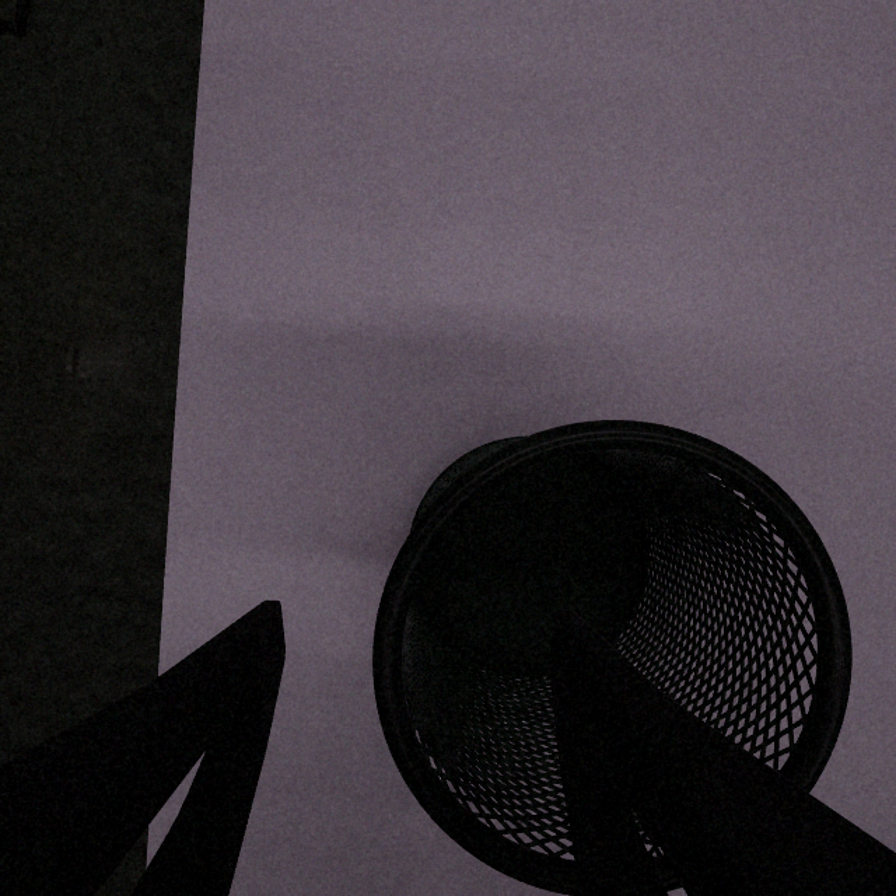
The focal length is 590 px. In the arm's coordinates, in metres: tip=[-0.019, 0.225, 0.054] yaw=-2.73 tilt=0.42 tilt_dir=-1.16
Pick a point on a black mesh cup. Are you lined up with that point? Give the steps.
Black mesh cup: pixel (487, 517)
Where the gripper would land: (425, 541)
Gap right in the image ≈ 0.021 m
Gap up in the image ≈ 0.009 m
Image right, in the arm's axes = (cos(yaw), sin(yaw)) = (cos(-2.73), sin(-2.73)) = (-0.916, -0.400)
Image up, in the arm's axes = (-sin(yaw), cos(yaw)) = (0.400, -0.916)
Move = gap right × image right + gap up × image up = 0.021 × (-0.916, -0.400) + 0.009 × (0.400, -0.916) = (-0.016, -0.017) m
Goal = tip + move = (-0.019, 0.225) + (-0.016, -0.017) = (-0.035, 0.208) m
Length of the move = √((-0.016)² + (-0.017)²) = 0.023 m
Lined up (within 0.02 m)? 0.023 ≥ 0.02, so no
